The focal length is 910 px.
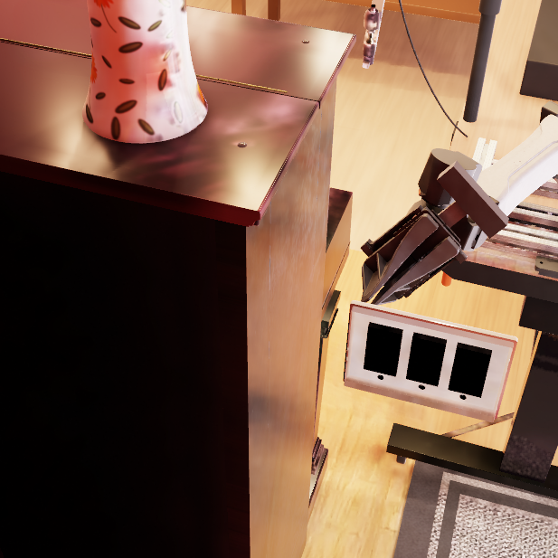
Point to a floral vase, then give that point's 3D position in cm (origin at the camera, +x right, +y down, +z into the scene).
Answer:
[151, 42], at (-13.4, -24.8, 94.7)

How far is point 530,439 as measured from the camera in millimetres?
1971

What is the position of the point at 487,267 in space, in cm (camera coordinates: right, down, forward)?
(38.4, -2.2, 168.0)

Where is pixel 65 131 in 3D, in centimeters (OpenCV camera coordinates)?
(-24.3, -16.8, 103.1)

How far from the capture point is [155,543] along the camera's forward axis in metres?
1.505

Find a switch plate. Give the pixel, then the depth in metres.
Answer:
(407, 348), 0.964 metres

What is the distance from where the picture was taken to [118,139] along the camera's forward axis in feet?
3.328

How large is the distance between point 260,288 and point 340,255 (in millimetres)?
705

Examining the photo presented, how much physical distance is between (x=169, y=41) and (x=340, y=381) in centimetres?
161.5

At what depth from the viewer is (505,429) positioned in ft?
7.706

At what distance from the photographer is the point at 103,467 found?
1.393 m

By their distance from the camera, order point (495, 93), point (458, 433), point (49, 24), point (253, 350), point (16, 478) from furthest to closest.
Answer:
1. point (458, 433)
2. point (495, 93)
3. point (16, 478)
4. point (49, 24)
5. point (253, 350)

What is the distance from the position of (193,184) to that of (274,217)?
139 millimetres

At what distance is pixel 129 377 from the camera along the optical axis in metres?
1.216

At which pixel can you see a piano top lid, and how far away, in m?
(222, 34), 1.197 m

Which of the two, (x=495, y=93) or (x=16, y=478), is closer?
(x=16, y=478)

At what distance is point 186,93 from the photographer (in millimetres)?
1017

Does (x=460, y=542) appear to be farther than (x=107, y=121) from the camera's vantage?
Yes

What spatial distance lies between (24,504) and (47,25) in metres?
0.811

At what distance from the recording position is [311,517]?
2.156 metres
